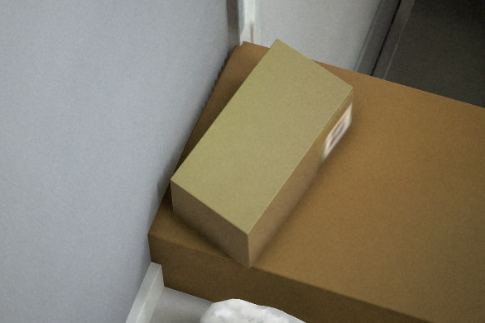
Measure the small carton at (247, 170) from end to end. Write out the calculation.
Actual size ≈ 15.6 cm
Edge pixels: (201, 234), (323, 67)
Apparent size = √((323 - 201)² + (234 - 67)²) = 207 px
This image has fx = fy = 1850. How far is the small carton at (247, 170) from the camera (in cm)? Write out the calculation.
Distance = focal length × actual size / apparent size = 1850 × 15.6 / 207 = 139.4 cm
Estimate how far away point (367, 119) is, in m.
1.43
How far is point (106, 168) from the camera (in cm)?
122.4
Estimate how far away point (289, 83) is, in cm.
138.5
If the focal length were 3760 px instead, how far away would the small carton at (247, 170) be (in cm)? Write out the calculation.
Distance = focal length × actual size / apparent size = 3760 × 15.6 / 207 = 283.4 cm
